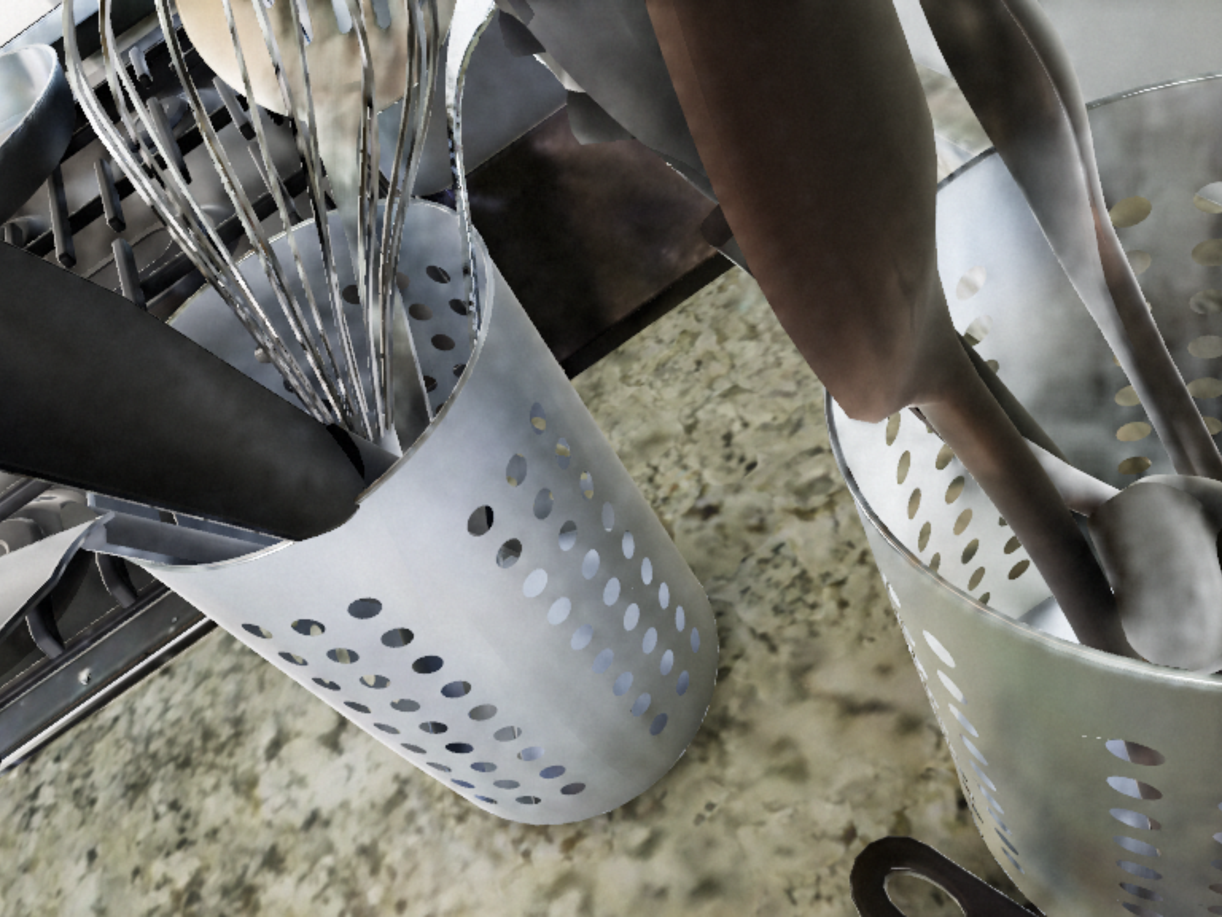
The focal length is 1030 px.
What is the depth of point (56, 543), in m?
0.176
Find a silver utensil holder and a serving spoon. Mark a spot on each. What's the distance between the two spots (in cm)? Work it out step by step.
Silver utensil holder: at (575, 623), depth ≈ 27.9 cm
Serving spoon: at (1001, 58), depth ≈ 18.0 cm
Offset across the image ≈ 13.5 cm
Depth offset = 27.9 − 18.0 = 9.9 cm
Total distance = √(offset across the image² + depth offset²) = √(13.5² + 9.9²) = 16.7 cm
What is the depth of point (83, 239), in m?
0.864
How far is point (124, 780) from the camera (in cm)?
45.0
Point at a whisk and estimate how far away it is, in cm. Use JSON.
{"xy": [384, 432], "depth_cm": 28.9}
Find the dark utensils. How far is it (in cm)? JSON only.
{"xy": [799, 91], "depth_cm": 10.0}
